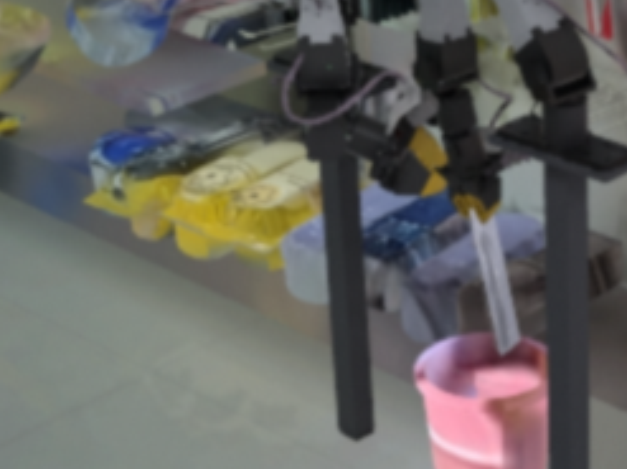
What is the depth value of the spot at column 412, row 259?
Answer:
Measured from the camera, the spot at column 412, row 259 is 3.31 m away.
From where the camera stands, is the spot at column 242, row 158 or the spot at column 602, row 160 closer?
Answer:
Of the spot at column 242, row 158 and the spot at column 602, row 160, nearest the camera position is the spot at column 602, row 160.
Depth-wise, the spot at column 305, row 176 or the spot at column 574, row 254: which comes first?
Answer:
The nearer to the camera, of the spot at column 305, row 176 and the spot at column 574, row 254, is the spot at column 574, row 254.
